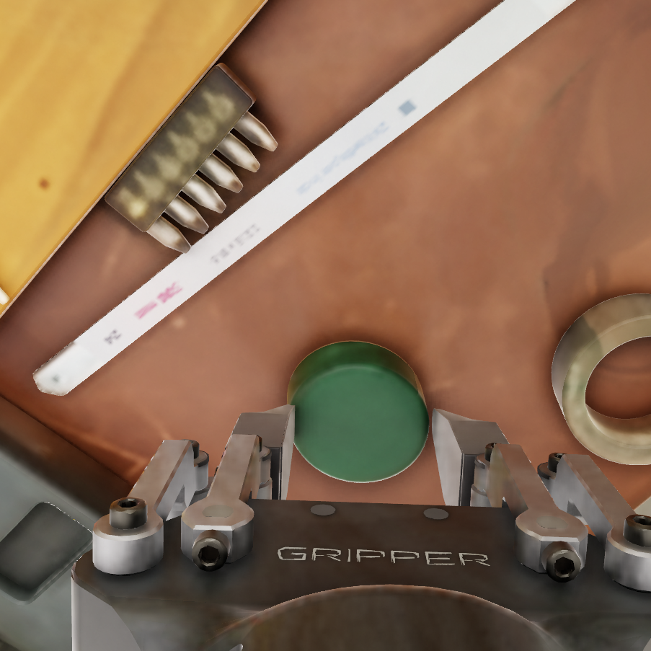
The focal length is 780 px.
Q1. Which of the surface at (339,107) and the surface at (119,407) is at the greater distance from the camera?
1) the surface at (339,107)
2) the surface at (119,407)
A1. 2

Q2. Quick one: depth of the long flat white strip @ (228,234)?
1) 31.2 cm
2) 22.1 cm
3) 15.6 cm
A2. 2

Q3. is the surface at (173,300) more distant from the lens than the surface at (339,592)
1) No
2) Yes
A3. 2

Q4. Need depth of the surface at (308,99) from the camera.
1) 43.5 cm
2) 20.6 cm
A4. 2

Q5. In this picture, how far from the camera is the surface at (532,494)?
1) 13.2 cm
2) 20.2 cm
A5. 1

Q6. Tell me if the surface at (179,169) is nearer to the camera than 47 cm.
1) Yes
2) No
A6. 1

Q7. Distance between the surface at (339,107) and the long flat white strip @ (228,234) please
1) 4.7 cm
2) 8.6 cm
3) 2.6 cm
A7. 1

Q8. What is the Euclidean distance between the surface at (532,494) and the surface at (173,300)?
1) 42.6 cm
2) 19.4 cm
3) 28.7 cm
4) 13.1 cm
A8. 4

